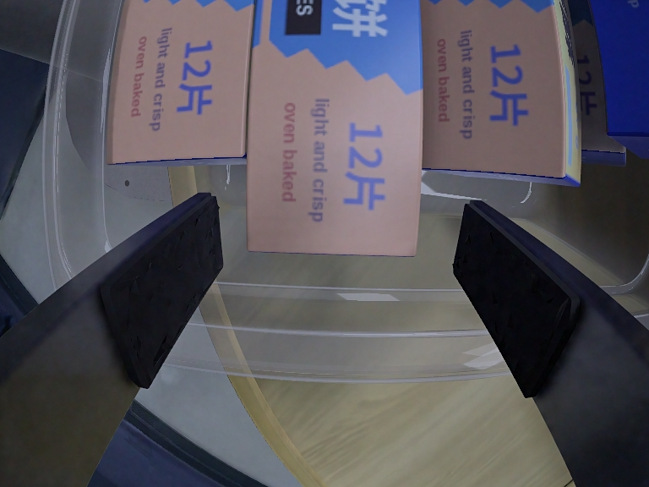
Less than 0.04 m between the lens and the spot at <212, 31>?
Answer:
No.
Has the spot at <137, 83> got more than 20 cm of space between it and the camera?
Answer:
No.
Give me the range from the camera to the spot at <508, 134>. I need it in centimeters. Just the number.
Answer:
8.4
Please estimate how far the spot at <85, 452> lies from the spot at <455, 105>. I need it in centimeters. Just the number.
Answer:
12.5
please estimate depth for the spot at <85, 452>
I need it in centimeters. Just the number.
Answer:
3.3
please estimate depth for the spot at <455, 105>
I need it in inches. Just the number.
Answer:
3.8
